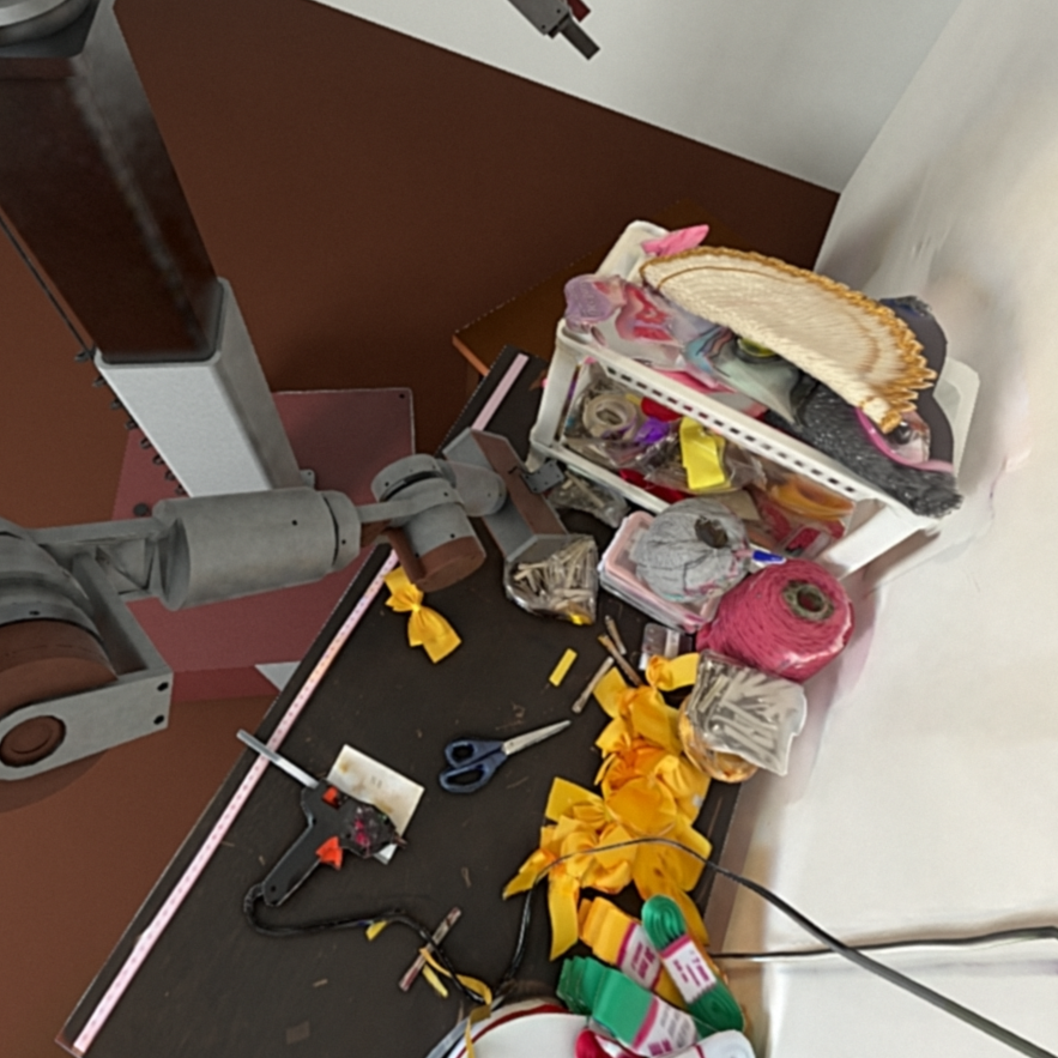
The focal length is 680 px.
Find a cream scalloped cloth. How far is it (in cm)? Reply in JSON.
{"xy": [840, 338], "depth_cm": 61.8}
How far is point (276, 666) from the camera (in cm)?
119.8
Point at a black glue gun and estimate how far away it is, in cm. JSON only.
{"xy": [327, 811], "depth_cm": 67.1}
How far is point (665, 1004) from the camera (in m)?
0.550
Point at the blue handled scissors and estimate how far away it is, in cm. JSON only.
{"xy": [484, 763], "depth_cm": 71.6}
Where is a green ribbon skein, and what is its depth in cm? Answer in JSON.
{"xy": [646, 1027], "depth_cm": 53.9}
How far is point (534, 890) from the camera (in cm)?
67.0
